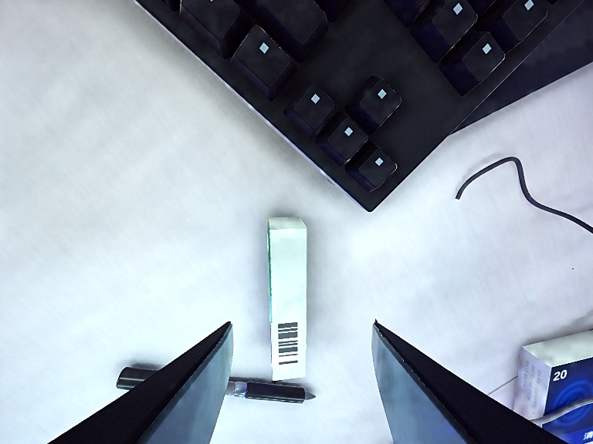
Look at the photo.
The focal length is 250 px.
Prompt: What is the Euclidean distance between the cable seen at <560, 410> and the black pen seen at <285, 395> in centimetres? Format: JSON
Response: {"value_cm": 21.3}

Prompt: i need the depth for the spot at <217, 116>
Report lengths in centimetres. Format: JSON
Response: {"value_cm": 13.5}

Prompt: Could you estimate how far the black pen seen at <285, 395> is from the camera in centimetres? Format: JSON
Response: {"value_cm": 17.4}

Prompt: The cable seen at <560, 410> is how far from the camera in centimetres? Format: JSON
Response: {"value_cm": 19.4}

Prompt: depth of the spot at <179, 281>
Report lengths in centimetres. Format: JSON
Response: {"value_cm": 15.3}

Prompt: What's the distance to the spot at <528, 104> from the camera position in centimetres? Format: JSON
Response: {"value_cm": 15.8}

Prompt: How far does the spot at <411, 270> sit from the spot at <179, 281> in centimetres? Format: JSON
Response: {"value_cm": 15.2}

